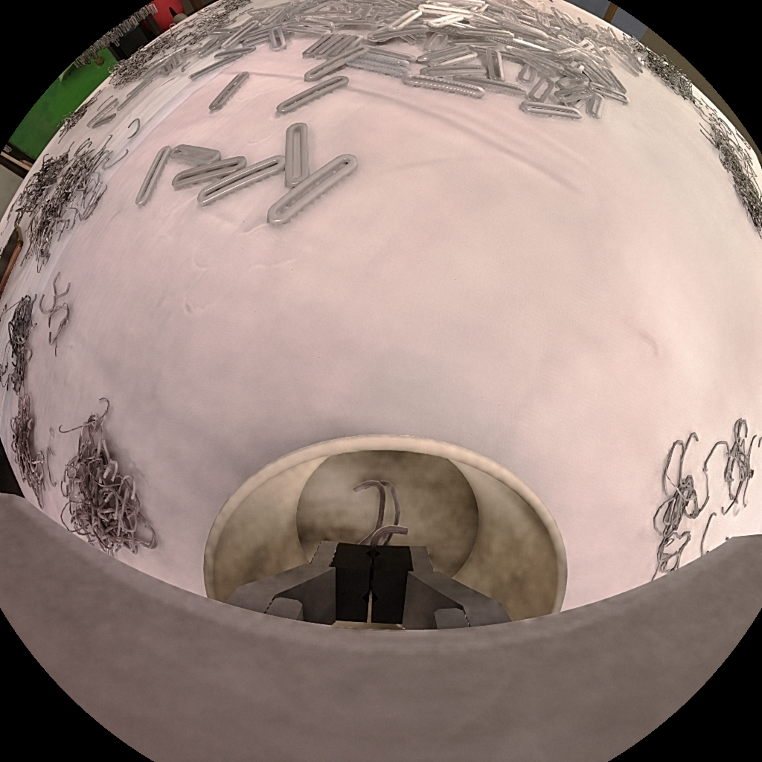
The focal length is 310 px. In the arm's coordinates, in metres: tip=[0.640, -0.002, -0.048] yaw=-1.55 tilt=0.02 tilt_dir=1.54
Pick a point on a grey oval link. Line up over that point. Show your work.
Grey oval link: at (289, 145)
Spot straight below the gripper: (378, 519)
Error right in the picture ≈ -0.063 m
Error up in the picture ≈ 0.196 m
Picture right, in the arm's axes = (cos(yaw), sin(yaw)) = (cos(-1.55), sin(-1.55)) = (0.021, -1.000)
Picture up, in the arm's axes = (-sin(yaw), cos(yaw)) = (1.000, 0.021)
Move = error right × picture right + error up × picture up = -0.063 × (0.021, -1.000) + 0.196 × (1.000, 0.021) = (0.195, 0.067) m
Goal = tip + move = (0.640, -0.002) + (0.195, 0.067) = (0.835, 0.065) m
Distance to move = √(0.195² + 0.067²) = 0.206 m
Lined up before the move (within 0.02 m)? 0.206 ≥ 0.02, so no
